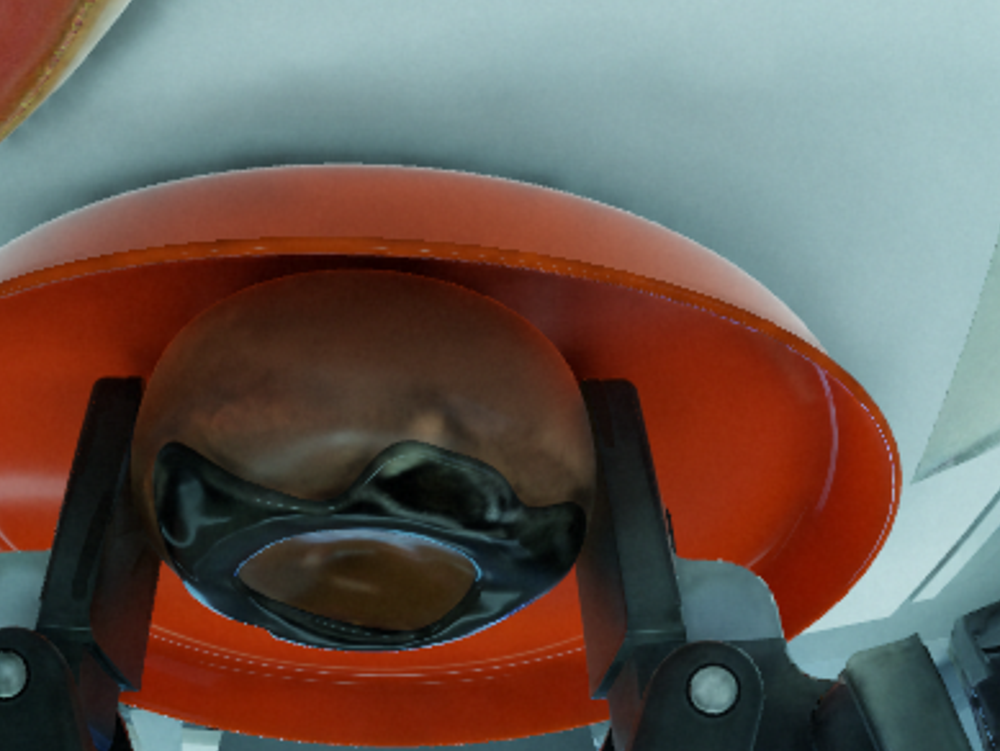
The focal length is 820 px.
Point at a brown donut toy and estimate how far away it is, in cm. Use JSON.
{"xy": [384, 433], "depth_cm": 8.0}
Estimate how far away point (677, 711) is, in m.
0.069
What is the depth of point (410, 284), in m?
0.092
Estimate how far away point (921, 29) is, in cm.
7.9
